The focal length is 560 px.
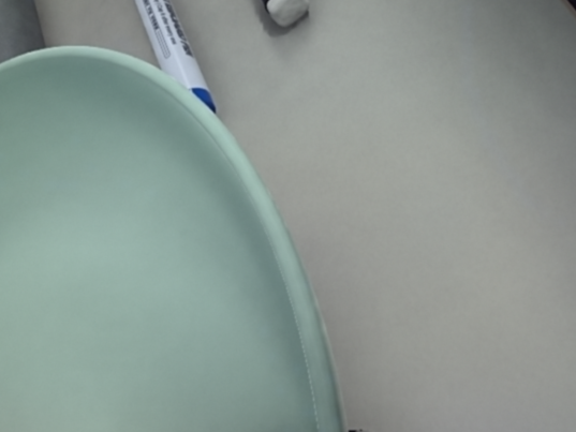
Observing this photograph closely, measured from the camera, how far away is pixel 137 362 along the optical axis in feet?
0.409

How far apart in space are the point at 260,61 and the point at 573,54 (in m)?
0.102

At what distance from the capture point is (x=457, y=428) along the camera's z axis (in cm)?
13.5

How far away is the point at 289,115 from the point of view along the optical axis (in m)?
0.189

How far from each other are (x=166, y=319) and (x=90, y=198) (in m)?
0.045

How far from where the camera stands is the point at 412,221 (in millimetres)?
156

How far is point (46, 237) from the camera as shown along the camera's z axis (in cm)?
15.6

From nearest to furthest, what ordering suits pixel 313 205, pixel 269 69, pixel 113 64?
pixel 113 64, pixel 313 205, pixel 269 69

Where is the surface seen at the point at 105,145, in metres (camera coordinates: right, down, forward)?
(-0.046, -0.018, 0.144)

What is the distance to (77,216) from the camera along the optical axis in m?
0.150

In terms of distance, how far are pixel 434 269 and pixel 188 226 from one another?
6.6 cm

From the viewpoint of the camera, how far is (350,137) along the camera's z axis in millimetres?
174

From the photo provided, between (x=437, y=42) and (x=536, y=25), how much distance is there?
27mm

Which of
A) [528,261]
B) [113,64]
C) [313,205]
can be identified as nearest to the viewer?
[113,64]

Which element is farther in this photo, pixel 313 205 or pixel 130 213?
pixel 313 205

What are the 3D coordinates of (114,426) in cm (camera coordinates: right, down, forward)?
(-3.8, 4.6, 12.4)

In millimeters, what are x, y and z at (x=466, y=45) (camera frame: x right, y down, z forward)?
(51, -49, 162)

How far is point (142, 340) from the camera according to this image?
0.412ft

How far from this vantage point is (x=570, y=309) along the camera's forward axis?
130 mm

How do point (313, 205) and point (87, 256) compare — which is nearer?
point (87, 256)

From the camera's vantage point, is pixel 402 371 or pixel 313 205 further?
pixel 313 205

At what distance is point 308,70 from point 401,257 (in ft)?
0.243
